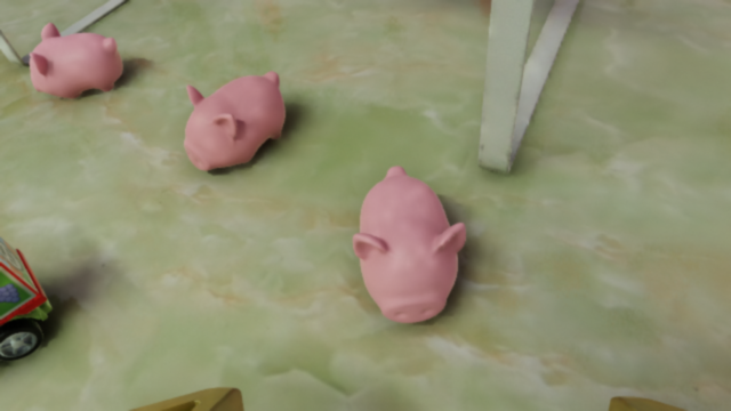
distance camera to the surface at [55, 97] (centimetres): 25.5
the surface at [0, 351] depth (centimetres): 14.6
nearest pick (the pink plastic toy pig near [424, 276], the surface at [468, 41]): pink plastic toy pig near [424, 276]
